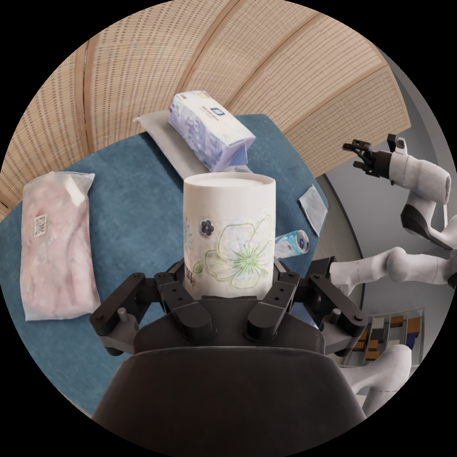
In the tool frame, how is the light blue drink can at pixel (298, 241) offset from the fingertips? Right: 14.9 cm, down: 2.6 cm, forward: 17.3 cm
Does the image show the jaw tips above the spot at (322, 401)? Yes
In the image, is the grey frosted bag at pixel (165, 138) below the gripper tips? No
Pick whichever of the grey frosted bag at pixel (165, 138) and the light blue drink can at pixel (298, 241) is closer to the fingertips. The light blue drink can
